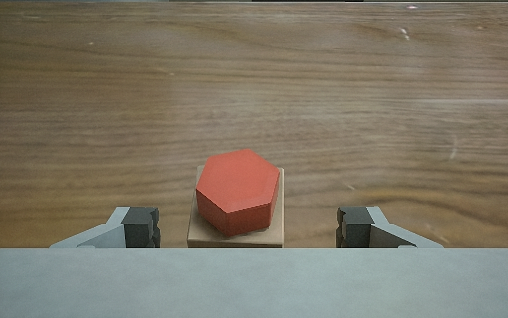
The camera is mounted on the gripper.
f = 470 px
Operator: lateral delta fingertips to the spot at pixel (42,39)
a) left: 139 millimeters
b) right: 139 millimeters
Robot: a
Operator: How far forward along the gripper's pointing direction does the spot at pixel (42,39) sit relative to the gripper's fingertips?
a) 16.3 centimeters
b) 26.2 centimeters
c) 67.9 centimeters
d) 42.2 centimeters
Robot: a
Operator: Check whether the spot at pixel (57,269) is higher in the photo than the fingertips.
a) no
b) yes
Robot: a
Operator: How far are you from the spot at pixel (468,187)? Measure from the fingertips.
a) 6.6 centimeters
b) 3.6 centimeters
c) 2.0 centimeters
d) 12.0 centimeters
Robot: d
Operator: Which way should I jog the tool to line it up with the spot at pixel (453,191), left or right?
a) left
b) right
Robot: b
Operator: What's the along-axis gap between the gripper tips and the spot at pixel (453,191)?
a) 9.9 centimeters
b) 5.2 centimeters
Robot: b
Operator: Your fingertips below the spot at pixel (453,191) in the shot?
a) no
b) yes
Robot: b
